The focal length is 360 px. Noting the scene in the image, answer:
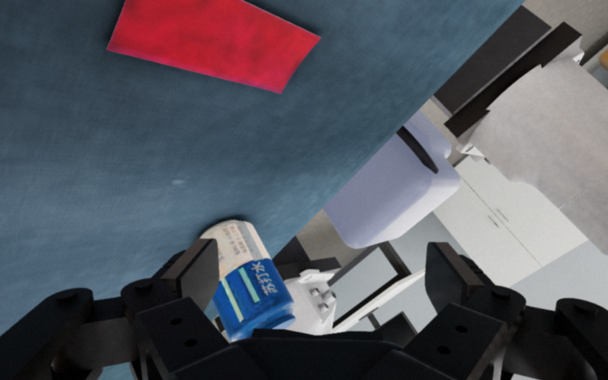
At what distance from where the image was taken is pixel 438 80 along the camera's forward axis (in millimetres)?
352

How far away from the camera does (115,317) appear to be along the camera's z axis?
99 millimetres

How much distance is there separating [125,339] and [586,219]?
473 millimetres

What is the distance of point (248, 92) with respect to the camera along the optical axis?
0.23 meters

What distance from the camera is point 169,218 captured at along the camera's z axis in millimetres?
302

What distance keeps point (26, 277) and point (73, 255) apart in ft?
0.11

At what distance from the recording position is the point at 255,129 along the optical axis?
265 mm

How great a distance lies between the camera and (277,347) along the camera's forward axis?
80mm

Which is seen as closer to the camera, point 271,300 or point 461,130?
point 271,300

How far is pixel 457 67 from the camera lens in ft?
1.16

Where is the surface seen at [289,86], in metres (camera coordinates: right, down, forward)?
(-0.010, -0.072, 0.245)

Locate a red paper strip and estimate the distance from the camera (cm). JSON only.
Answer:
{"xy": [193, 34], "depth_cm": 17.4}

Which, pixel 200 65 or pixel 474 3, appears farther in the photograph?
pixel 474 3

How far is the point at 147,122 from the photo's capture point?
0.681 feet

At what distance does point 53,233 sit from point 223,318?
14.9 cm

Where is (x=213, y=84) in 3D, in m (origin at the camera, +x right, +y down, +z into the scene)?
(-0.053, -0.062, 0.210)

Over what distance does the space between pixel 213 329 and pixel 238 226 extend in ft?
0.90
